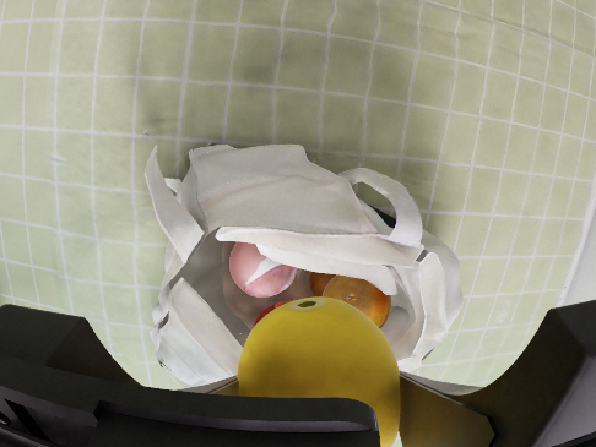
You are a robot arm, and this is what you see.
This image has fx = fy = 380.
The Euclidean distance from the gripper fingertips to the pink ball at (274, 274) is 4 in.
